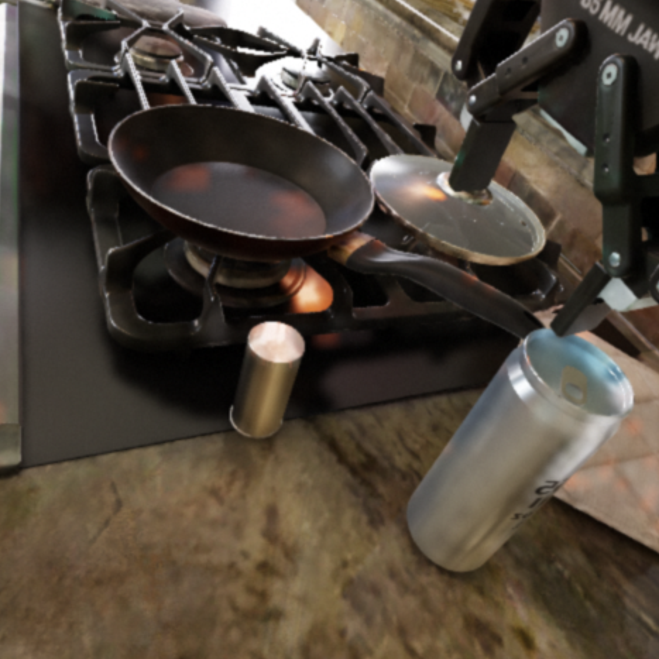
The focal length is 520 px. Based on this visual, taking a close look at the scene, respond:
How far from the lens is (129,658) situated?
0.25 m

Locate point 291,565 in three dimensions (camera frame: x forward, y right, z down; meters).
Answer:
(0.294, -0.020, 0.129)

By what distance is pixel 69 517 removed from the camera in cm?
28.3

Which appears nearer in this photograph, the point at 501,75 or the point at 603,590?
the point at 501,75

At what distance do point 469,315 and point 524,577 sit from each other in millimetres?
218

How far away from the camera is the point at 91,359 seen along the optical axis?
0.36 meters

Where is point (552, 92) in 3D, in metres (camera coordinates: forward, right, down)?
(0.182, 0.081, -0.086)

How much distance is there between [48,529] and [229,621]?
0.335 feet

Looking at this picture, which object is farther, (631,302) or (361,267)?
(361,267)

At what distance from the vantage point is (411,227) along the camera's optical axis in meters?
0.47

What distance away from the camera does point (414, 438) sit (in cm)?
38.0

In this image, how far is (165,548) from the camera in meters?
0.28

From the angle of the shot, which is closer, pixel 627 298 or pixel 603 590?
pixel 627 298

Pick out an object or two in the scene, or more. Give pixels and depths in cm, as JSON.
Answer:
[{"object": "pan", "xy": [244, 164], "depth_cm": 48.1}, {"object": "glass lid", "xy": [497, 223], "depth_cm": 49.0}, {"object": "can", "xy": [548, 408], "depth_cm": 22.1}, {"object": "grate", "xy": [115, 280], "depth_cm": 36.7}]

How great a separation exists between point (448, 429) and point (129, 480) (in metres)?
0.22

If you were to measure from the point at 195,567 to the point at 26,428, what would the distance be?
12.7 centimetres

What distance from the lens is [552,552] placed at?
1.119 feet

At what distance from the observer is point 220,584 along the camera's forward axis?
0.28 metres
